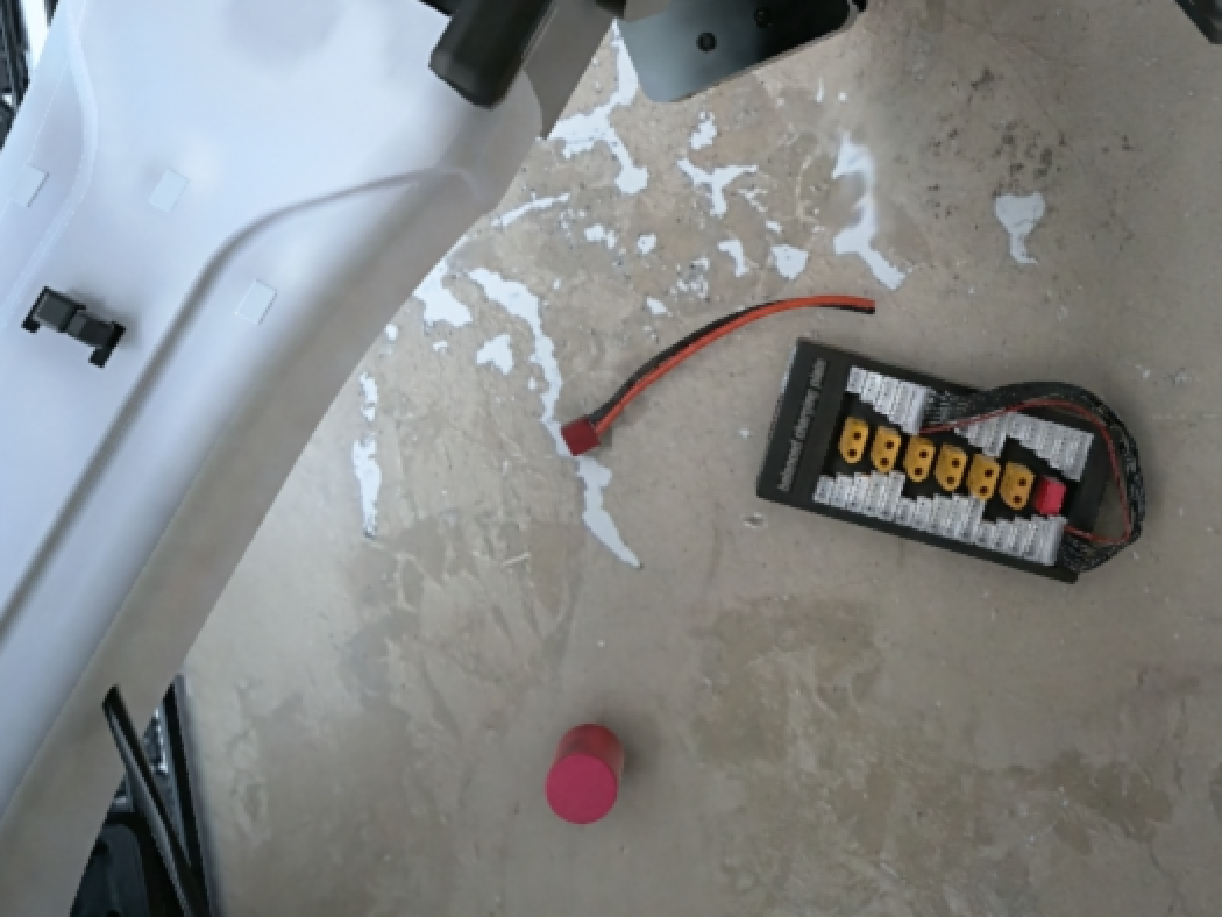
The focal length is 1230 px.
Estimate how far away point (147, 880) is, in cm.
51.3
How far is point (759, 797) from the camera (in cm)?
53.1
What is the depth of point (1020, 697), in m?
0.529
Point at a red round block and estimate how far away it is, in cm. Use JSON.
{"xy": [578, 794], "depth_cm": 49.8}
